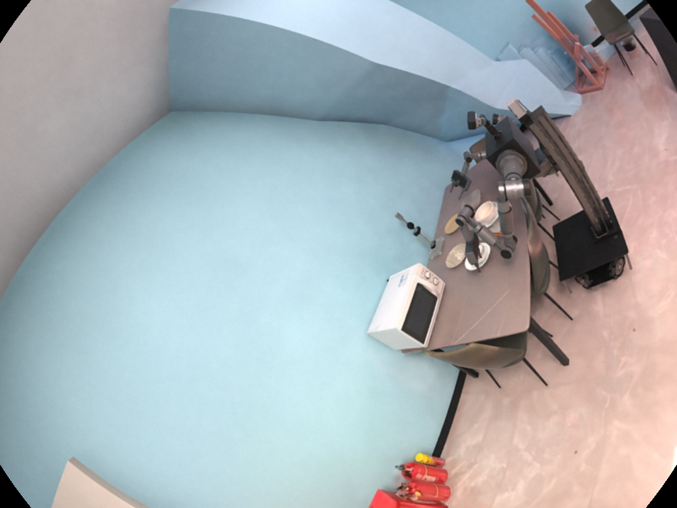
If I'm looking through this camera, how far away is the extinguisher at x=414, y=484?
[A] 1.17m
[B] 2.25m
[A] 1.17m
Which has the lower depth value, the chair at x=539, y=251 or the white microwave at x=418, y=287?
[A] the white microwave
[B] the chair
[B] the chair
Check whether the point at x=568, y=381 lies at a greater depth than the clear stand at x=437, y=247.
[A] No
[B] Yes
[A] No
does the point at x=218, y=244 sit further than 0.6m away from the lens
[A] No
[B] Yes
[B] Yes
